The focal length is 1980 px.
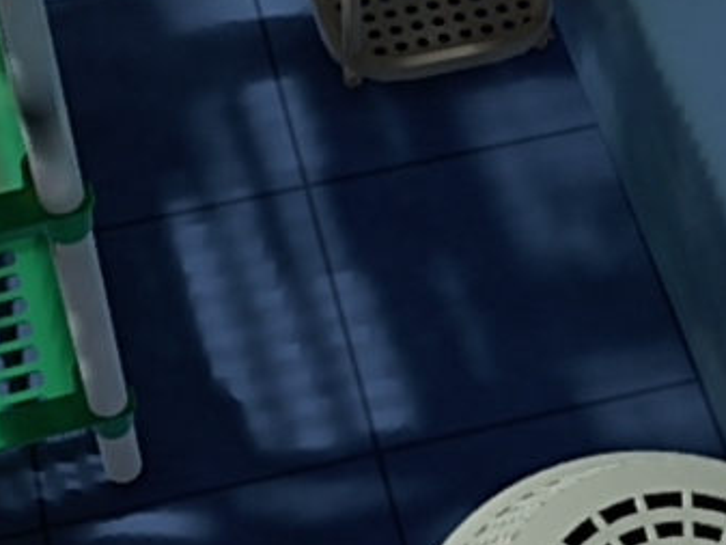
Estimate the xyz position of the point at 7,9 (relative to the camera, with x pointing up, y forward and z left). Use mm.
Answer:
(110, 823, 148)

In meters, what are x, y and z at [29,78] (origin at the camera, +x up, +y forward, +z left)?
(0.085, 0.861, 0.146)

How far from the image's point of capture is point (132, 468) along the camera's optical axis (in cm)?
117.1

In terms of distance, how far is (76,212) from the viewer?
948 mm

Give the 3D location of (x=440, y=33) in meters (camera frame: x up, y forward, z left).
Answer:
(0.162, 1.340, -0.053)

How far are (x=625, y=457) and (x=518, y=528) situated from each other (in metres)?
0.084

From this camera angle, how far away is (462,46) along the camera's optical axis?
4.372 ft

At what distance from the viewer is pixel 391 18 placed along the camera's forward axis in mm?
1347

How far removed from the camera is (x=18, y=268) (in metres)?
1.236

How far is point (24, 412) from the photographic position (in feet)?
3.657

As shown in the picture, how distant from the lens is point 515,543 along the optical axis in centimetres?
68.7

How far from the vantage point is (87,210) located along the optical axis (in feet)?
3.113

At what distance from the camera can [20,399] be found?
118.4 centimetres
